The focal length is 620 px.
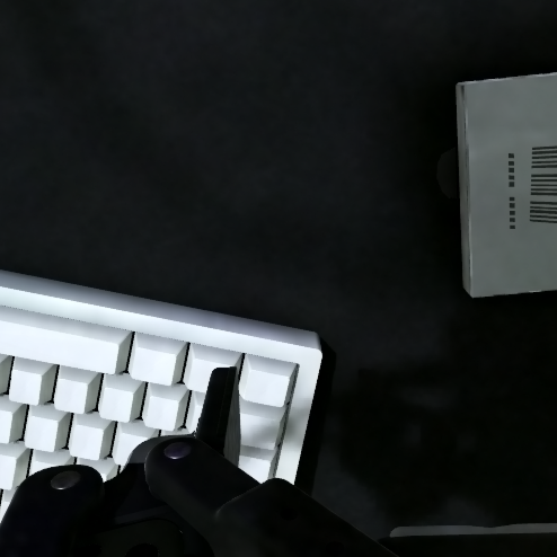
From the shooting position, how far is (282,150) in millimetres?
257

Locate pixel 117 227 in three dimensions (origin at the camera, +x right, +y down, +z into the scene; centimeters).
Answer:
(-7.0, -2.2, 26.7)

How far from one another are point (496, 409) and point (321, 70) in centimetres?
17.5

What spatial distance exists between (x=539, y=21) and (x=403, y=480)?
0.704ft

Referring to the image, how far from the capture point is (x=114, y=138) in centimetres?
25.5

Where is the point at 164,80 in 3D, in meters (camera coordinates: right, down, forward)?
(-0.047, -0.082, 0.248)

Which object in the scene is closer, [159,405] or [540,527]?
[540,527]

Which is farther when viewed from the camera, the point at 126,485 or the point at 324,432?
the point at 324,432

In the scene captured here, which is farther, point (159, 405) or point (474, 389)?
point (474, 389)

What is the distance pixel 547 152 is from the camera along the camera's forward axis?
245 mm

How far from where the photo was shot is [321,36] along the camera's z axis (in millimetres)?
243

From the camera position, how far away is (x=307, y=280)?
10.79 inches

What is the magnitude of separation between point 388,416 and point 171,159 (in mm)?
154

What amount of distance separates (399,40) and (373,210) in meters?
0.071

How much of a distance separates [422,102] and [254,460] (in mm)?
166

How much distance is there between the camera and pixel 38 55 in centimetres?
24.5

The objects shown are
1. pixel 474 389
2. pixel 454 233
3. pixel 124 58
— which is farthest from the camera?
pixel 474 389

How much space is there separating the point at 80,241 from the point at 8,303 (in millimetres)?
39

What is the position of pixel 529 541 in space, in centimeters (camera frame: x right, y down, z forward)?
(3.6, 3.8, 9.3)

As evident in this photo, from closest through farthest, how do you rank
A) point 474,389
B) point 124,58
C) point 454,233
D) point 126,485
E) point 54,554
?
point 54,554, point 126,485, point 124,58, point 454,233, point 474,389

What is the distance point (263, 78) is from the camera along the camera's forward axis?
248 mm

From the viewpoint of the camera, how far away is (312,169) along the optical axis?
10.20 inches

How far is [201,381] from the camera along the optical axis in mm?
261
